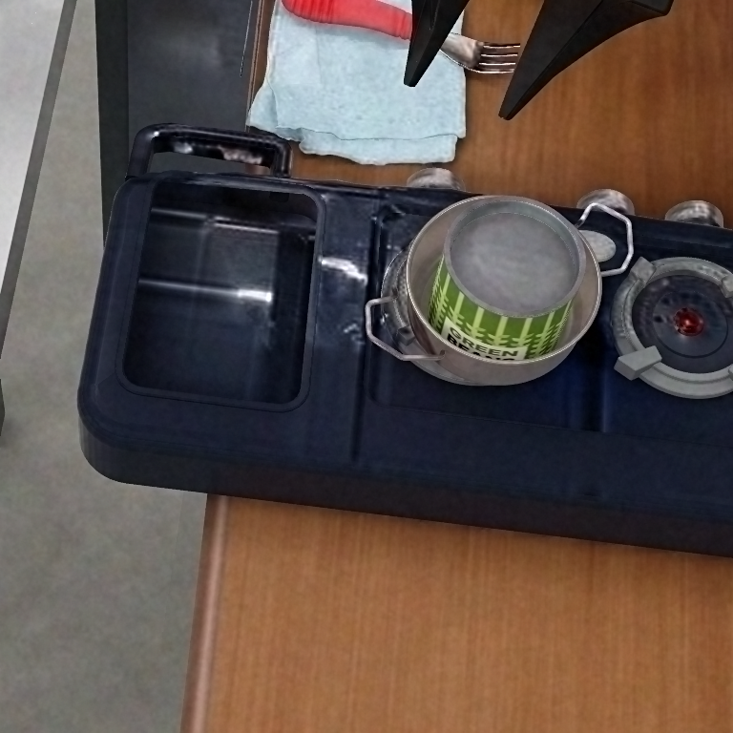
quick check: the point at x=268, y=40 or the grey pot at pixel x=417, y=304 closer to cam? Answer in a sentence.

From the camera's viewpoint, the closer of the point at x=268, y=40 and the grey pot at pixel x=417, y=304 is the grey pot at pixel x=417, y=304.

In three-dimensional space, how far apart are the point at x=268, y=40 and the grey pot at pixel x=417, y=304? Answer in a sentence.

Going straight from the point at x=268, y=40 to the grey pot at pixel x=417, y=304 covers 23.8 cm.

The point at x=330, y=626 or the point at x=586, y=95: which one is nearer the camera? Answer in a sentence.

Looking at the point at x=330, y=626 and the point at x=586, y=95, what sits nearer the lens is the point at x=330, y=626.

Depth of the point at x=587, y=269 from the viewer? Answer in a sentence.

From where the picture was taken, the point at x=587, y=269 is about 85.5 cm away.

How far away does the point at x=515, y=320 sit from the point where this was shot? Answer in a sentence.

The photo places the point at x=515, y=320 at a depth of 80.3 cm.

